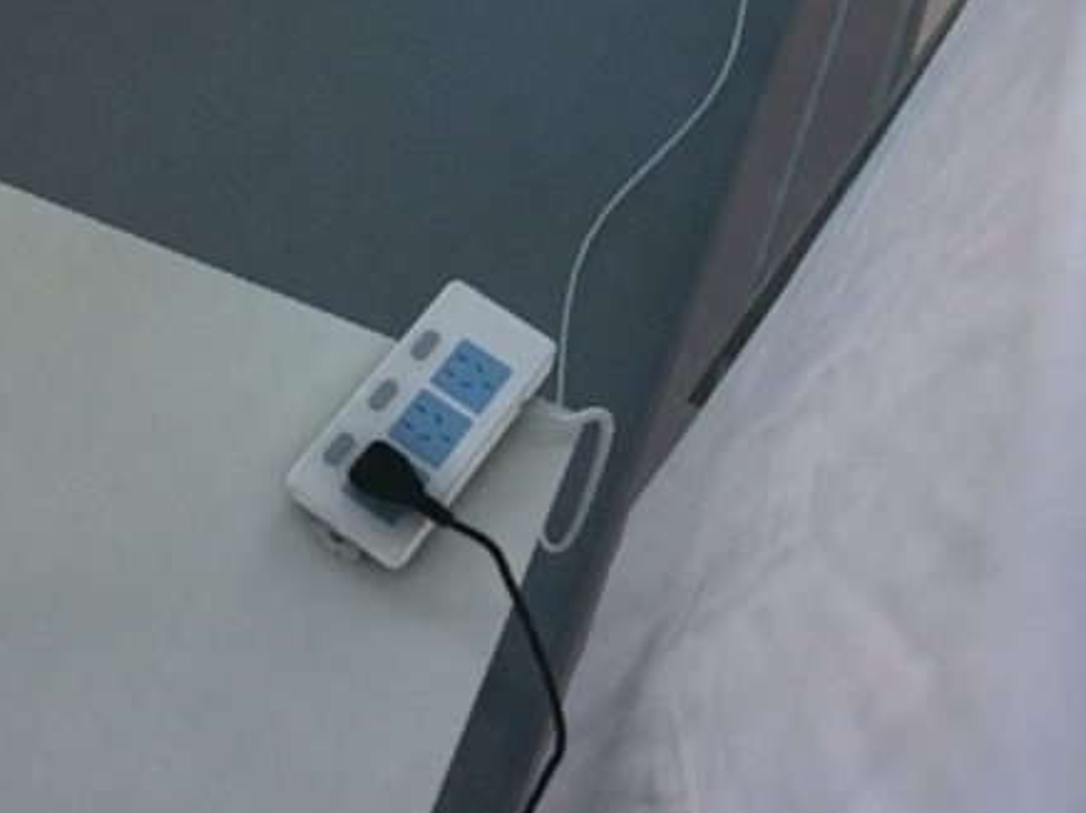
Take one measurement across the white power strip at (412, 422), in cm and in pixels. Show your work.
Real size ≈ 8.2 cm
Endpoints: (363, 385), (474, 469)
Apparent size = √((474 - 363)² + (469 - 385)²) = 139 px
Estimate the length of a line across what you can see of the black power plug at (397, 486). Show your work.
Real size ≈ 6.1 cm
Endpoints: (357, 457), (449, 523)
Apparent size = √((449 - 357)² + (523 - 457)²) = 113 px
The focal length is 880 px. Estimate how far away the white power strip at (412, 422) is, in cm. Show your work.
Distance from the camera = focal length × real size / apparent size = 880 × 8.2 / 139 = 51.9 cm
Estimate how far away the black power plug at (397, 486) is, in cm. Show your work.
Distance from the camera = focal length × real size / apparent size = 880 × 6.1 / 113 = 47.5 cm
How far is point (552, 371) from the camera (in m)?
1.397
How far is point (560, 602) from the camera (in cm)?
125.8
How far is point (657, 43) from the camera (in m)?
1.681
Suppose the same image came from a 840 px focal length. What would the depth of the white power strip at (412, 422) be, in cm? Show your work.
Distance from the camera = focal length × real size / apparent size = 840 × 8.2 / 139 = 49.6 cm
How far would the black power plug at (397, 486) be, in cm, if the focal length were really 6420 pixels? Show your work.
Distance from the camera = focal length × real size / apparent size = 6420 × 6.1 / 113 = 346.6 cm
